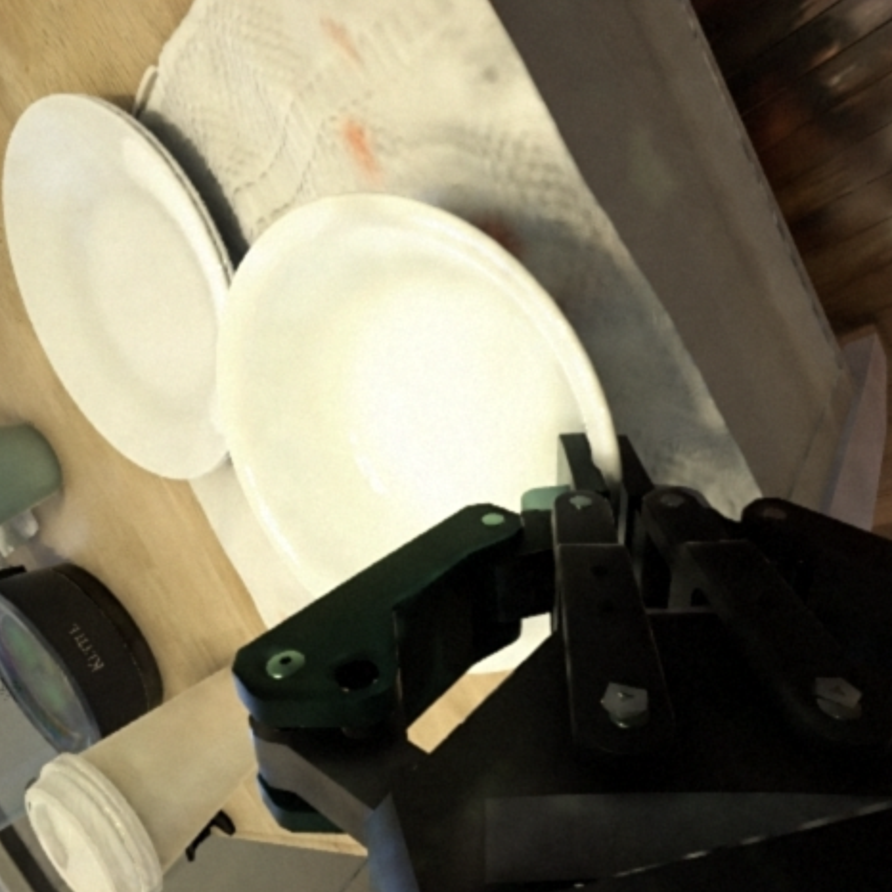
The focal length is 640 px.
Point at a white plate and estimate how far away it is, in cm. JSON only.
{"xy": [119, 339], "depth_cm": 33.4}
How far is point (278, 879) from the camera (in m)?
1.646
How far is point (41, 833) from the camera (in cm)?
34.3
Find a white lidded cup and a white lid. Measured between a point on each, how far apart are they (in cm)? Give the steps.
White lidded cup: at (201, 757), depth: about 35.2 cm
White lid: at (89, 856), depth: about 31.5 cm
Gap in the image plane: about 4.9 cm
Depth gap = 35.2 - 31.5 = 3.7 cm
Total distance = sqrt(gap in the image plane^2 + depth gap^2) = sqrt(4.9^2 + 3.7^2) = 6.1 cm
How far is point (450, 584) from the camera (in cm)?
10.9
